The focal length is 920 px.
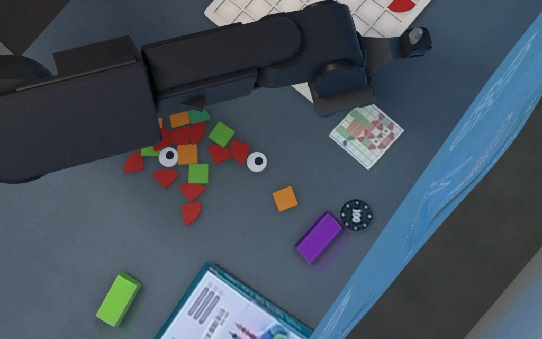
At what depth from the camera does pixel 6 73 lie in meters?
0.83

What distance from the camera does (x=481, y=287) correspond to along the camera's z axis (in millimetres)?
1820

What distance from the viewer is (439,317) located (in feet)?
5.97

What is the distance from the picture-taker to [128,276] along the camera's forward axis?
1.16 metres

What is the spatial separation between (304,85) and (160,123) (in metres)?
0.19

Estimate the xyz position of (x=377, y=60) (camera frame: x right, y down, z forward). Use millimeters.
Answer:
(115, -118, 1000)

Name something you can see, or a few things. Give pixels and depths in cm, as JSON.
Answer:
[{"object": "yellow-orange square tile", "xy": [287, 201], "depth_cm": 114.8}, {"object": "pattern card", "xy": [375, 130], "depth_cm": 115.1}, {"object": "green square tile", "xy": [221, 133], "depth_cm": 117.6}, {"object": "black round chip", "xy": [358, 208], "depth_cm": 113.5}, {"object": "purple block", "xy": [313, 237], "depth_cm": 112.9}, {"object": "red quarter circle tile", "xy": [187, 188], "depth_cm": 117.0}]

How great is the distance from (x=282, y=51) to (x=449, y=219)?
1055 mm

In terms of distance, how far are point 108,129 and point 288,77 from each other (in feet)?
0.63

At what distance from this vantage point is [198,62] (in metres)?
0.86

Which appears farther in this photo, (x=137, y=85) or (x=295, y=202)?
(x=295, y=202)

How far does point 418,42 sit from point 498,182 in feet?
3.04

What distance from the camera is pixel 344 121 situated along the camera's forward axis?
3.801ft

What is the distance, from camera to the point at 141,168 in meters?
1.18

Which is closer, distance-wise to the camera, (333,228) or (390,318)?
(333,228)

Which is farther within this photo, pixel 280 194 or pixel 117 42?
pixel 280 194

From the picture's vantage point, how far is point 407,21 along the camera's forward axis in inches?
45.93

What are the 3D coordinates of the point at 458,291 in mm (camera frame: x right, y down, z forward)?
(369, 241, 1825)
